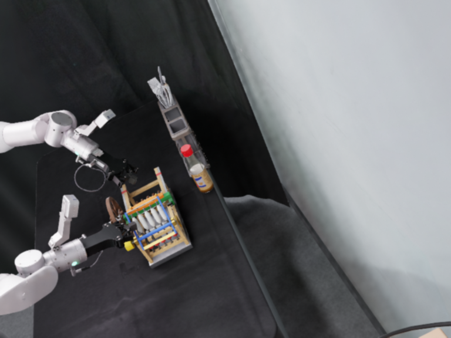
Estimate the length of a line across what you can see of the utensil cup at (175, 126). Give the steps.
True size ~ 5.1 cm
Edges: (169, 129), (185, 122)
Size in pixels = sqrt((185 - 169)**2 + (129 - 122)**2) = 17 px
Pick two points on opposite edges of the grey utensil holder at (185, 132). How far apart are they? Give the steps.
True size ~ 6.2 cm
Edges: (170, 135), (189, 125)
Size in pixels = sqrt((189 - 170)**2 + (135 - 125)**2) = 21 px
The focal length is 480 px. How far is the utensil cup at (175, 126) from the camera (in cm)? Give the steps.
Distance from the camera = focal length * true size / size in pixels = 480 * 5.1 / 17 = 144.0 cm
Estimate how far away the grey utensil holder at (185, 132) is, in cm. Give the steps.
Distance from the camera = focal length * true size / size in pixels = 480 * 6.2 / 21 = 141.7 cm
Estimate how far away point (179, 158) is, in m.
1.60
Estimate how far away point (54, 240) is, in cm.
109.8
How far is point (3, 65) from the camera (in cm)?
189.2
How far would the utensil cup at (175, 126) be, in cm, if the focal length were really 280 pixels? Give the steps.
Distance from the camera = focal length * true size / size in pixels = 280 * 5.1 / 17 = 84.0 cm
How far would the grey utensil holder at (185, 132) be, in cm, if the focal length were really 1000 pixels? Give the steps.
Distance from the camera = focal length * true size / size in pixels = 1000 * 6.2 / 21 = 295.2 cm
